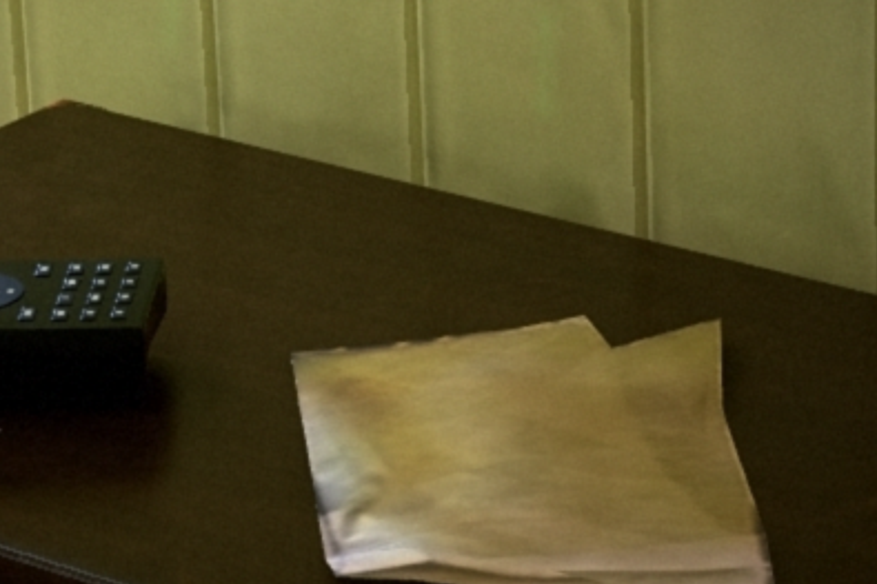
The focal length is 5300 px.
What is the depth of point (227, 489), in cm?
137.3
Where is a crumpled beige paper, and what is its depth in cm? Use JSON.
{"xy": [560, 509], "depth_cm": 133.5}
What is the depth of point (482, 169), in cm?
160.4
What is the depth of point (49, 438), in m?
1.411
